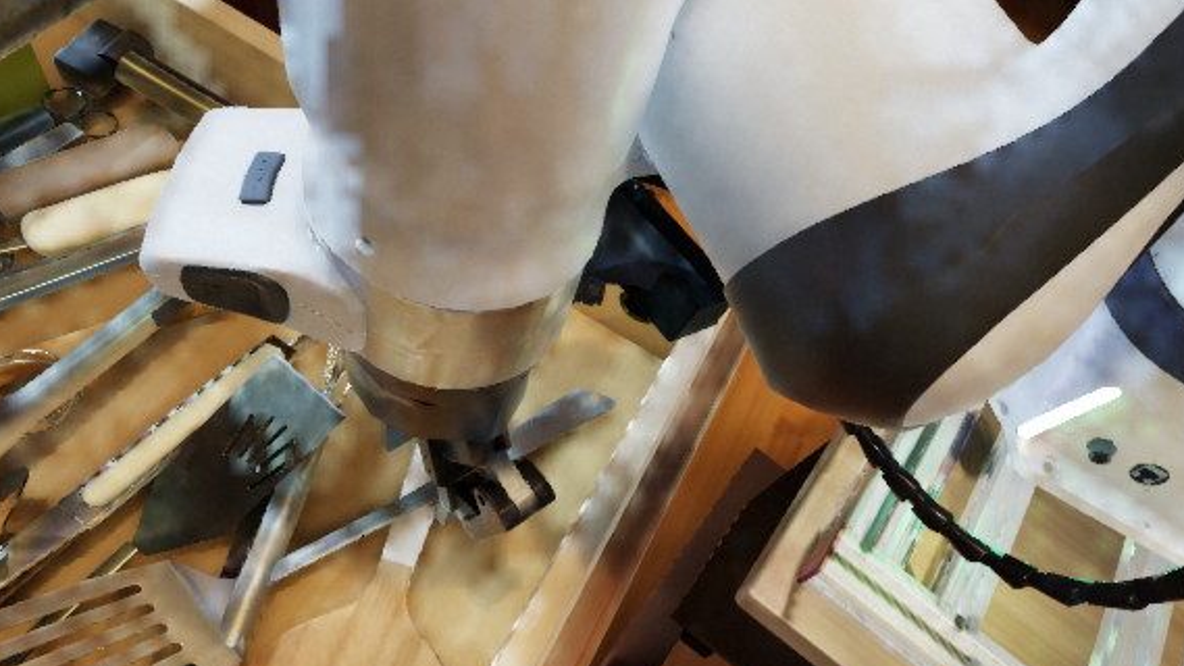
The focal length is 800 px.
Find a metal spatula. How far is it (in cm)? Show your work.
Pixel: (211, 504)
Edge pixels: (142, 553), (311, 384)
Size in pixels = sqrt((311 - 142)**2 + (553 - 384)**2) = 239 px
Real size ~ 11.5 cm
Depth = focal length * real size / size in pixels = 800 * 11.5 / 239 = 38.5 cm
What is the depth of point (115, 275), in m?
0.451
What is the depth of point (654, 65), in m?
0.181
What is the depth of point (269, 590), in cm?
39.6
